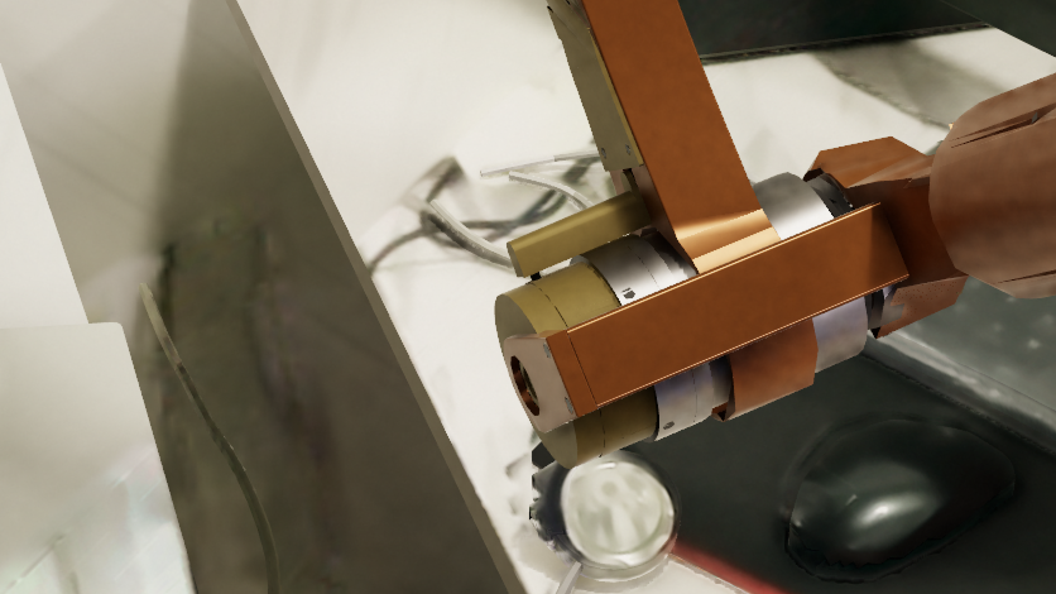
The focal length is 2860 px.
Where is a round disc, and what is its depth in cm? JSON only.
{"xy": [632, 525], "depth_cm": 108.9}
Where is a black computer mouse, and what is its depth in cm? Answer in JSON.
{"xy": [903, 464], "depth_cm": 112.5}
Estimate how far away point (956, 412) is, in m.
1.186
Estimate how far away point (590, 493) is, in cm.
109.5
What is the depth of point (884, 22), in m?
1.438
